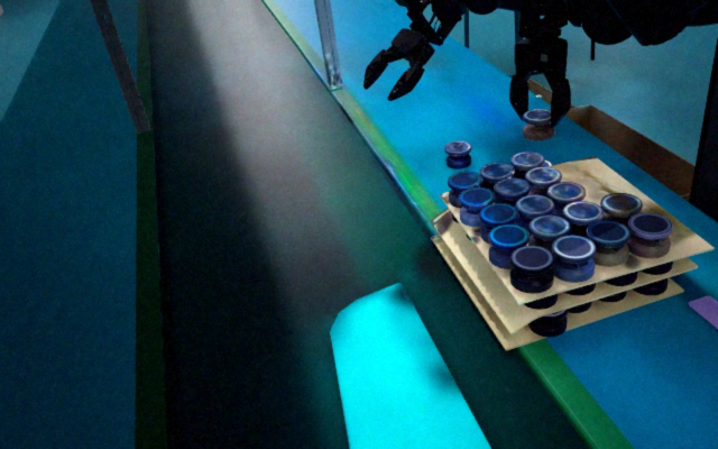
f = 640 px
Input: What distance separates the spool-shaped cylinder at (598, 232) from the camera, in feet?
Output: 3.1 feet
Input: What distance separates the surface at (58, 291) from the camera, in feet?
Output: 4.1 feet
Input: What distance separates the bright cyan sheet at (378, 367) from the camera, in feet?
Output: 3.2 feet
Input: What distance separates the surface at (361, 367) from the camera, in feet?
Output: 3.2 feet
Input: What distance separates the surface at (478, 85) from the camera, in feet?
Output: 6.0 feet
Input: What distance separates the surface at (655, 298) from the camera, in feet?
Output: 3.3 feet
